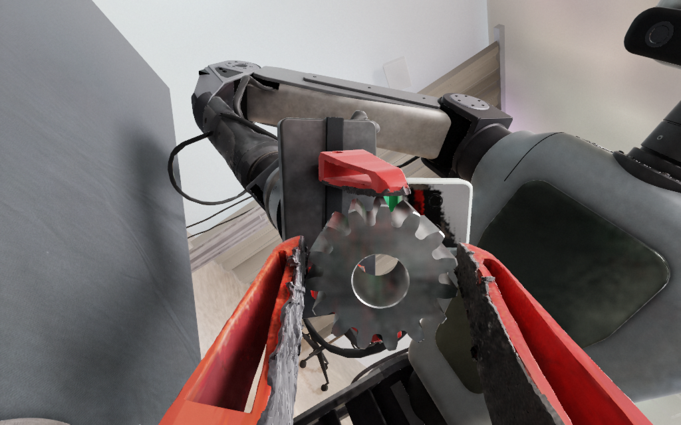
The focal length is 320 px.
(1) Tell me the distance between the silver gear near column 415, row 245 and the spot at pixel column 366, row 143. (Unit: centimeters) Roughly is fine.
Solution: 10 cm
(2) What's the camera's distance to the silver gear near column 415, row 245 in centimeters? Roughly is fine.
Solution: 9 cm or so.
(3) From the camera's point of view, which is nearer: the spot at pixel column 136, row 99 or the spot at pixel column 408, row 307?
Solution: The spot at pixel column 408, row 307 is in front.
